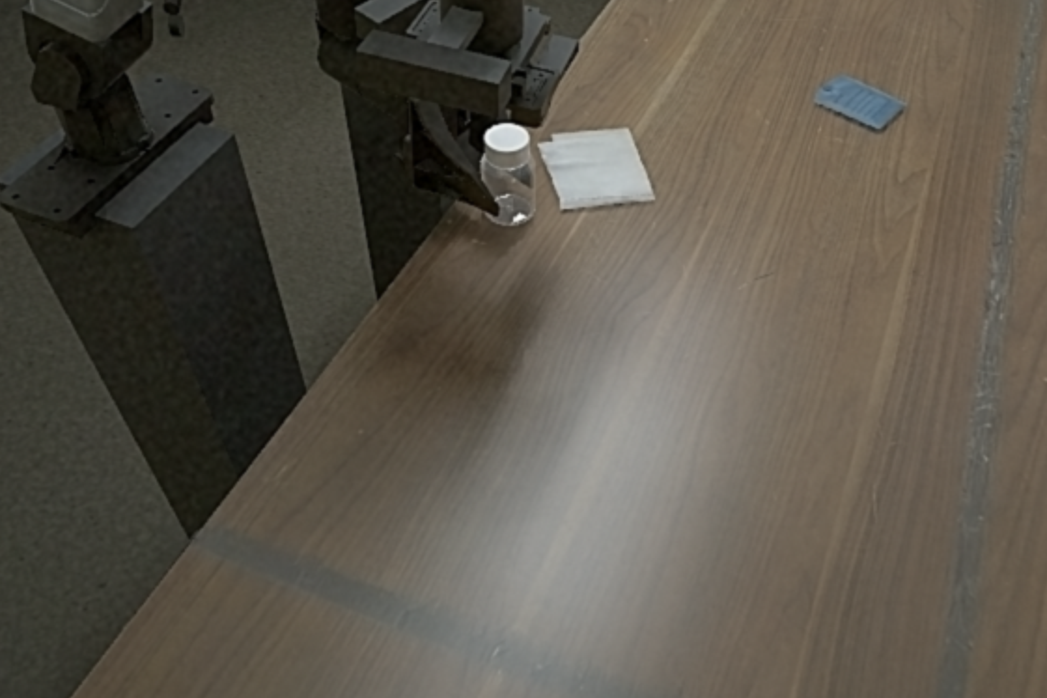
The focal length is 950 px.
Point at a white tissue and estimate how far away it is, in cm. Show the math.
Location: (579, 167)
Edge pixels: (549, 172), (641, 163)
Size in the image = sqrt((641 - 549)^2 + (172 - 163)^2) = 92 px
Actual size ≈ 8.9 cm
Distance from the camera = focal length * actual size / size in the image = 950 * 8.9 / 92 = 91.9 cm
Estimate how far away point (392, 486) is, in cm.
65.3
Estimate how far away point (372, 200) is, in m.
1.447
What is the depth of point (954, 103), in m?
1.010
